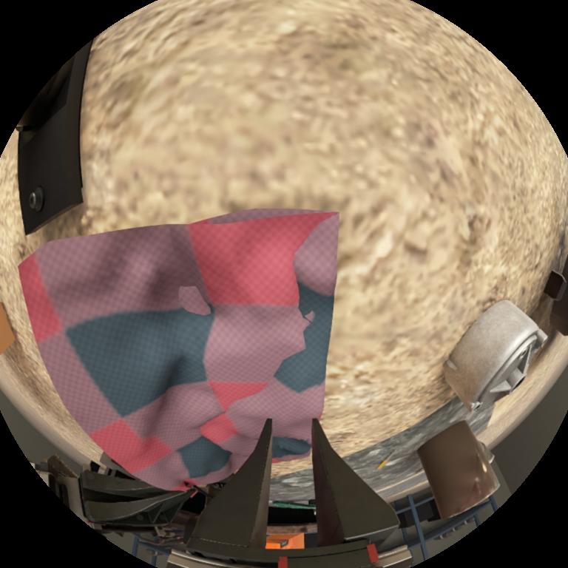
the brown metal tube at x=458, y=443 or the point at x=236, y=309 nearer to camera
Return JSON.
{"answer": "point at x=236, y=309"}
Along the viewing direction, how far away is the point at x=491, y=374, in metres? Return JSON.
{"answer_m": 0.094}
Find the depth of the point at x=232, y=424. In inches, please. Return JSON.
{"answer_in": 5.2}
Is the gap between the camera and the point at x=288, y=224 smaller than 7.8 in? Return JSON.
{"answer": true}
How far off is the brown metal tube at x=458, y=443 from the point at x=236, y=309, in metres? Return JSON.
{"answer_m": 0.397}
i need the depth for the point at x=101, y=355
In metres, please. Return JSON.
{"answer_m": 0.064}
